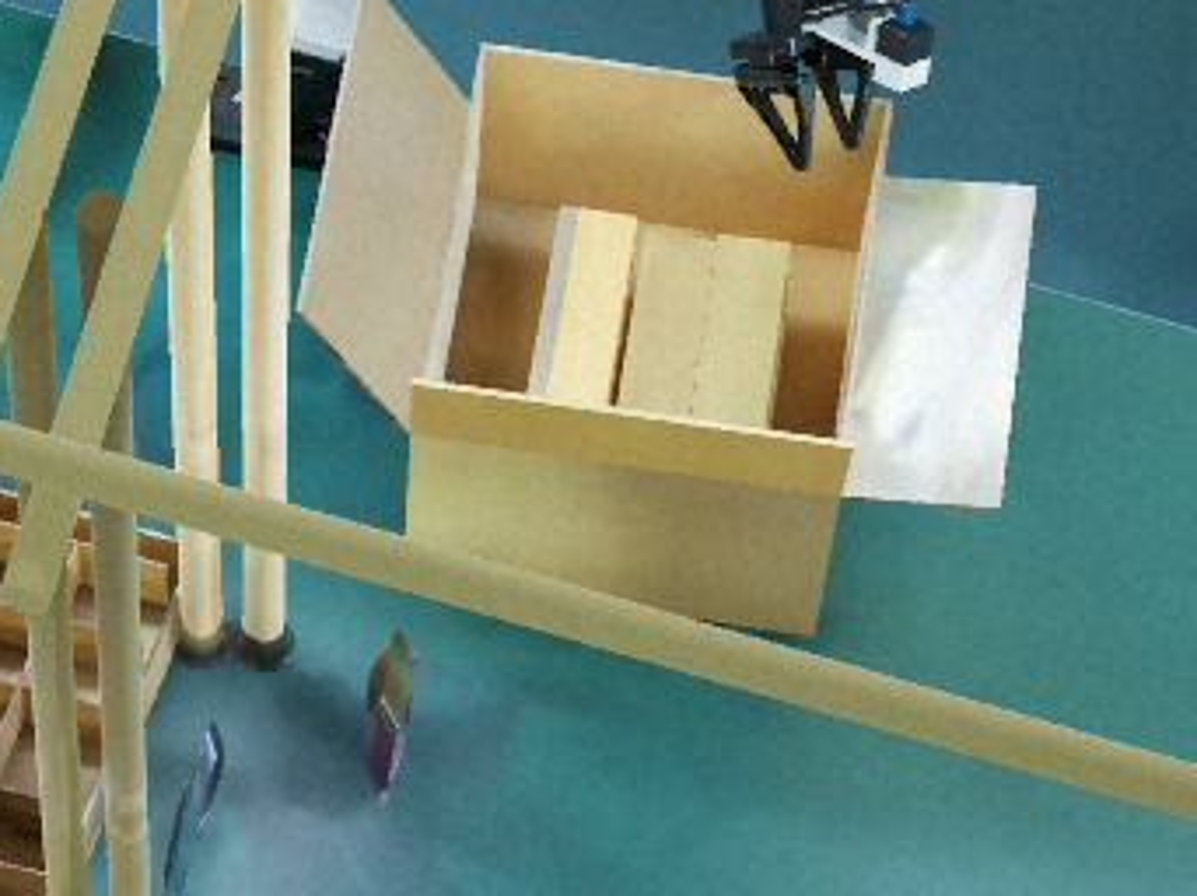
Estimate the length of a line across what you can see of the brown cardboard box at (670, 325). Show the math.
Actual span ≈ 5.4 cm
Endpoints: (630, 319), (702, 330)
Span in pixels = √((702 − 630)² + (330 − 319)²) = 73 px
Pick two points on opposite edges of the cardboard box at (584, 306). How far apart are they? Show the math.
Actual span ≈ 6.3 cm
Endpoints: (543, 299), (625, 313)
Span in pixels = √((625 − 543)² + (313 − 299)²) = 83 px
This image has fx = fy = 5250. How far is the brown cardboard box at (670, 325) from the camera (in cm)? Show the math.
Distance from the camera = focal length × actual span / span in pixels = 5250 × 5.4 / 73 = 388.4 cm
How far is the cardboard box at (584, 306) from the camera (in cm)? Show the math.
Distance from the camera = focal length × actual span / span in pixels = 5250 × 6.3 / 83 = 398.5 cm
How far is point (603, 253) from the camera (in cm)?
394.9
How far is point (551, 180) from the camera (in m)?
4.07
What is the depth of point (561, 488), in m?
3.79
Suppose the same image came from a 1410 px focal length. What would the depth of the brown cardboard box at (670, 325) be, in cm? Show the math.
Distance from the camera = focal length × actual span / span in pixels = 1410 × 5.4 / 73 = 104.3 cm
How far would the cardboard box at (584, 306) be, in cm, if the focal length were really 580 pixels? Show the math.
Distance from the camera = focal length × actual span / span in pixels = 580 × 6.3 / 83 = 44.0 cm
